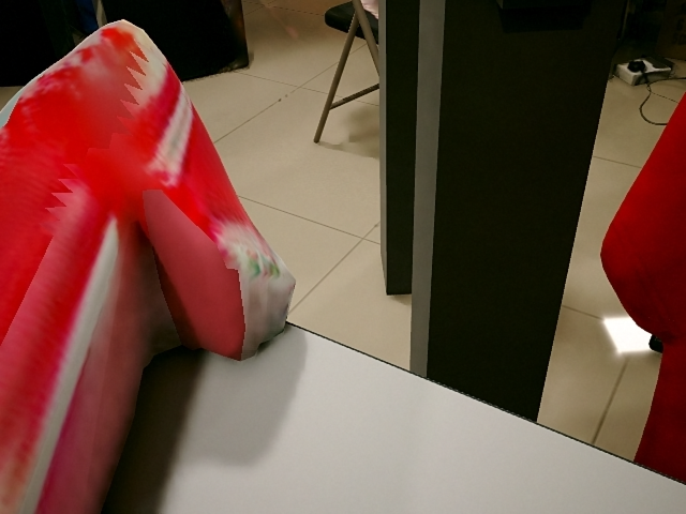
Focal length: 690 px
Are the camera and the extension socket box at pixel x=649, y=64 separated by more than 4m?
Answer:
no
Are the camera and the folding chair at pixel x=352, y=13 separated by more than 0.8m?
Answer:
yes
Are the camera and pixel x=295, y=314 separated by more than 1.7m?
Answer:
no
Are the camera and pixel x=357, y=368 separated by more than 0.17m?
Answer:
yes
